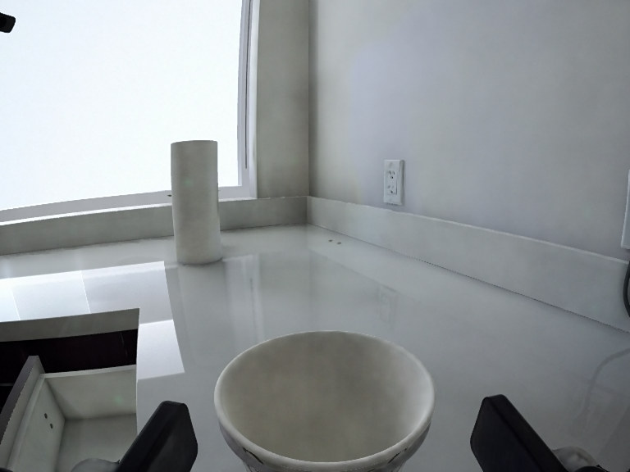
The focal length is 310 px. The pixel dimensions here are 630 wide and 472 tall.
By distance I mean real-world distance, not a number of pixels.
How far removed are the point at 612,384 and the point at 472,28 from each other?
2.171ft

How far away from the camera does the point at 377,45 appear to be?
75.6 cm

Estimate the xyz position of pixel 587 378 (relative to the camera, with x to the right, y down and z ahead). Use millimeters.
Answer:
(306, 160, 230)

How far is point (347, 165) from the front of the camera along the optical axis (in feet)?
3.18

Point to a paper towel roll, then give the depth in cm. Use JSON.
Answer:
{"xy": [194, 176], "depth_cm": 63.5}

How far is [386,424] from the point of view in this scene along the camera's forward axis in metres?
0.14

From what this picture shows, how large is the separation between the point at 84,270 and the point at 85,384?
35.4 centimetres

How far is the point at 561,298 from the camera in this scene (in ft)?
1.32

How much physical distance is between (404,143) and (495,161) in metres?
0.26

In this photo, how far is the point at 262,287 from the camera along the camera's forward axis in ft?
1.81

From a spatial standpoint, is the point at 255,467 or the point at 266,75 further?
the point at 266,75

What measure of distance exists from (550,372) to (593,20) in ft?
1.76

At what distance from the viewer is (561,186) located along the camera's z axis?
404mm

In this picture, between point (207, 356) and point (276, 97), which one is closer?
point (207, 356)

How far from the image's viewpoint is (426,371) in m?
0.12

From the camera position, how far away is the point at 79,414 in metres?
0.34

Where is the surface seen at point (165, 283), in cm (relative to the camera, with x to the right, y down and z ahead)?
(-29.0, 9.2, 55.5)

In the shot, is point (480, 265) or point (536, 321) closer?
point (536, 321)
